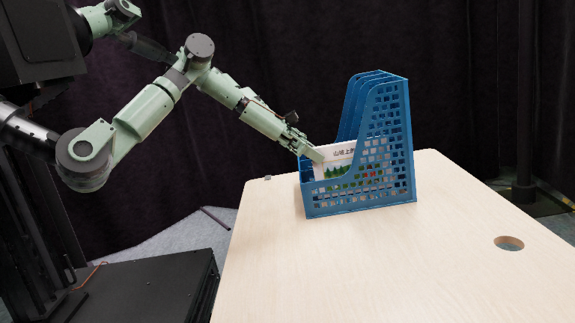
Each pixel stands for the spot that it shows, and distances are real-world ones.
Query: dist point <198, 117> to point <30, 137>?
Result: 1.91 m
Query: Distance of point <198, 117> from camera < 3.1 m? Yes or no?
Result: yes
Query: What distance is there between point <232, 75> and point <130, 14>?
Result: 1.00 m
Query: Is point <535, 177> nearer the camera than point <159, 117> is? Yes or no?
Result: no
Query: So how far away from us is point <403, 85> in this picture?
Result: 0.76 m
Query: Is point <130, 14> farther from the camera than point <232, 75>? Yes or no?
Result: no
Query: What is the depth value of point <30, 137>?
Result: 0.52 m
